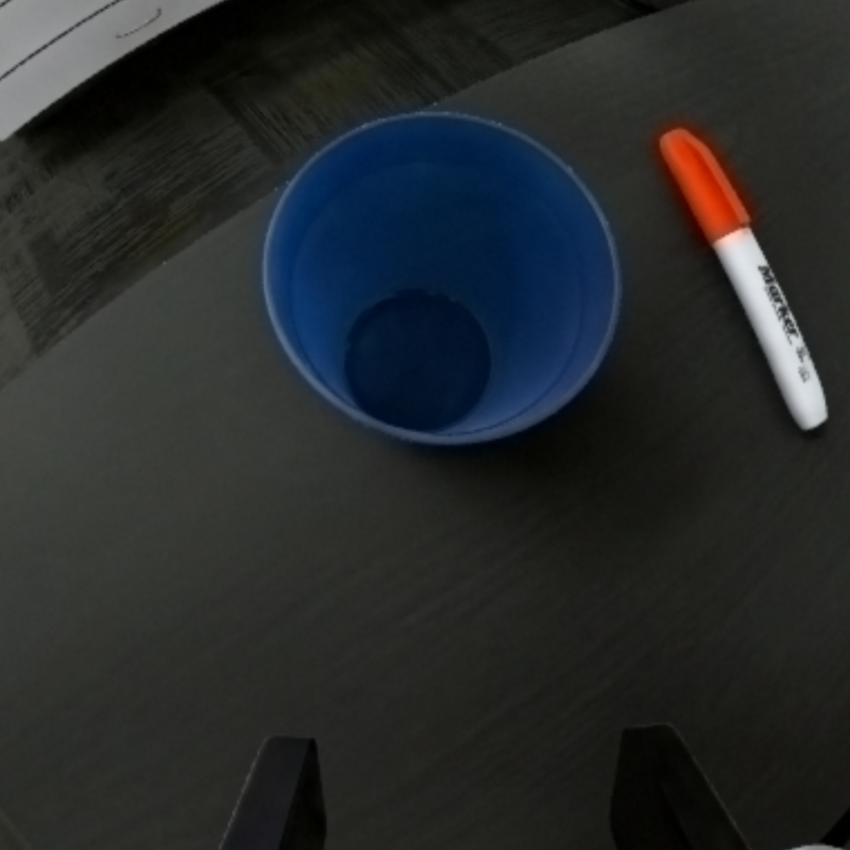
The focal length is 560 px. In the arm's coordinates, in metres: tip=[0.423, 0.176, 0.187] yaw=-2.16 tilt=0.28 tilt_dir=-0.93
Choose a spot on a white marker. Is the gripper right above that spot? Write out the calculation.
White marker: at (806, 410)
Spot straight below the gripper: (414, 627)
Gap right in the picture: about 0.154 m
Gap up in the picture: about 0.072 m
Picture right, in the arm's axes = (cos(yaw), sin(yaw)) = (cos(-2.16), sin(-2.16)) = (-0.556, -0.831)
Picture up, in the arm's axes = (-sin(yaw), cos(yaw)) = (0.831, -0.556)
Move = gap right * picture right + gap up * picture up = 0.154 * (-0.556, -0.831) + 0.072 * (0.831, -0.556) = (-0.026, -0.168) m
Target = tip + move = (0.423, 0.176) + (-0.026, -0.168) = (0.397, 0.008) m
Distance to move = sqrt((-0.026)^2 + (-0.168)^2) = 0.170 m
Lined up (within 0.02 m)? 0.170 >= 0.02, so no
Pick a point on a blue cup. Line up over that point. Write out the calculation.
Blue cup: at (513, 274)
Spot straight below the gripper: (414, 627)
Gap right in the picture: about 0.026 m
Gap up in the picture: about 0.107 m
Picture right, in the arm's axes = (cos(yaw), sin(yaw)) = (cos(-2.16), sin(-2.16)) = (-0.556, -0.831)
Picture up, in the arm's axes = (-sin(yaw), cos(yaw)) = (0.831, -0.556)
Move = gap right * picture right + gap up * picture up = 0.026 * (-0.556, -0.831) + 0.107 * (0.831, -0.556) = (0.074, -0.081) m
Target = tip + move = (0.423, 0.176) + (0.074, -0.081) = (0.497, 0.095) m
Distance to move = sqrt(0.074^2 + (-0.081)^2) = 0.110 m
Lined up to begin with (within 0.02 m)? 0.110 >= 0.02, so no
